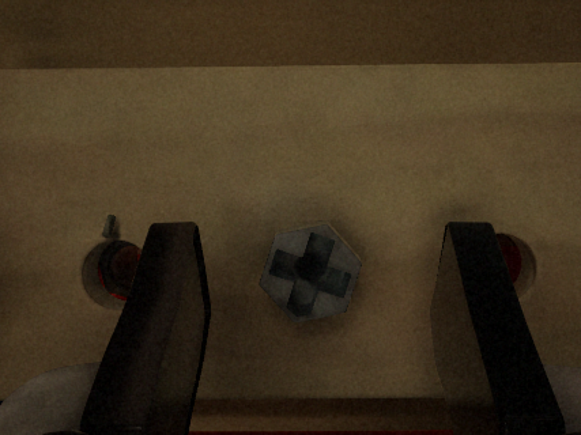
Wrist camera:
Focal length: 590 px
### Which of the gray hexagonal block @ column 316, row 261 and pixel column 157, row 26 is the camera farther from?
pixel column 157, row 26

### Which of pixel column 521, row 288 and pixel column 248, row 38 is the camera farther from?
pixel column 248, row 38

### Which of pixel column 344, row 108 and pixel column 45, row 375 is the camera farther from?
pixel column 344, row 108

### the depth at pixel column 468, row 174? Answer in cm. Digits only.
12.0

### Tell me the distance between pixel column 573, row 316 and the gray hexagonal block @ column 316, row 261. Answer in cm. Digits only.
5.5

